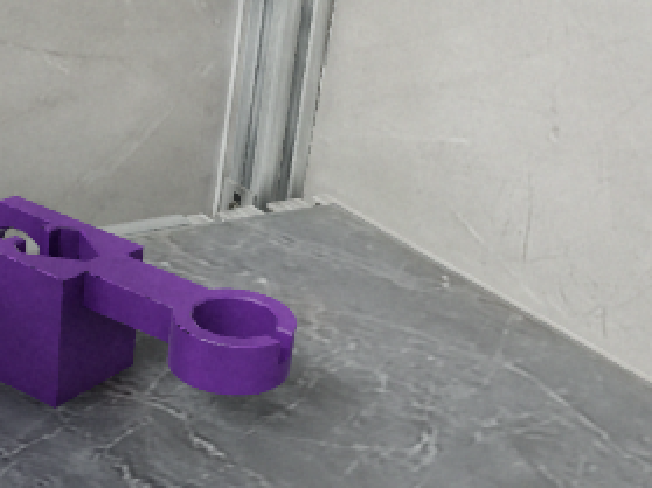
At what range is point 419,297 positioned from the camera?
0.45m

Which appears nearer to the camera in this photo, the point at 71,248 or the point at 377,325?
the point at 71,248

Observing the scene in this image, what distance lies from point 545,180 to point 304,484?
20.9 centimetres

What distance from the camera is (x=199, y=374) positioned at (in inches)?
12.21

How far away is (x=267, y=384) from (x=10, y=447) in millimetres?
77

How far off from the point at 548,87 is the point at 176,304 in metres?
0.22

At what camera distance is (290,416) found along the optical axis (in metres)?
0.36

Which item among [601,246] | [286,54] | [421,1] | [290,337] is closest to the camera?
[290,337]

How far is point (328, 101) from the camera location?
58.2cm

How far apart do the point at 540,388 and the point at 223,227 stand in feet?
0.55

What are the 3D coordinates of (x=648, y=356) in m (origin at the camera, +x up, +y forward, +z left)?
(-0.047, 0.448, -0.134)

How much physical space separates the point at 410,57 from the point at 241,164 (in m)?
0.12

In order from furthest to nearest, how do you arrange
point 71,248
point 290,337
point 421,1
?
point 421,1 > point 71,248 > point 290,337

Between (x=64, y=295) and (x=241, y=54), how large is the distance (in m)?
0.28

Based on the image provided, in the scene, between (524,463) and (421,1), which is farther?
(421,1)

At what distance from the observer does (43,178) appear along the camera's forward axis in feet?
1.75

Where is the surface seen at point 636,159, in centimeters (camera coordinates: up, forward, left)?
(3.4, 44.0, -12.7)

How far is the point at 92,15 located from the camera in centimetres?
51.6

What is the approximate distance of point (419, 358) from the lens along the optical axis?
40.6 cm

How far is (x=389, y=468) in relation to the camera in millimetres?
339

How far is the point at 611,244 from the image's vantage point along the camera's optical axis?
45.5cm

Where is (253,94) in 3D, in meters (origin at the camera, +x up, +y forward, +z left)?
(0.079, 0.579, 0.038)

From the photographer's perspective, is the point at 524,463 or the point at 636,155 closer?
the point at 524,463
